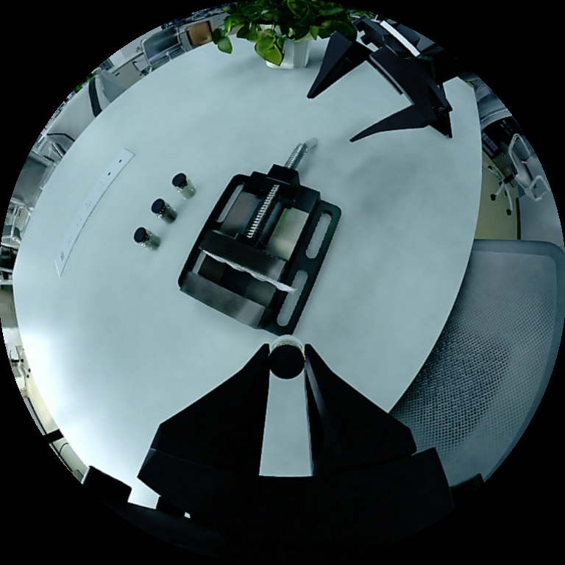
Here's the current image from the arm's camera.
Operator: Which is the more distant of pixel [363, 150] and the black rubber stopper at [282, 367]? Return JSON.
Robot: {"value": "pixel [363, 150]"}
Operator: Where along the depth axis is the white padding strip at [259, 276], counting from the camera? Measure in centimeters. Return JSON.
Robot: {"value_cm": 15.2}
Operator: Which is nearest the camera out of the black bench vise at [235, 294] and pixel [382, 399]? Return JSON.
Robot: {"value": "black bench vise at [235, 294]"}
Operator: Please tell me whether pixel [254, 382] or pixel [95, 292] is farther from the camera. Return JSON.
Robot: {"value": "pixel [95, 292]"}
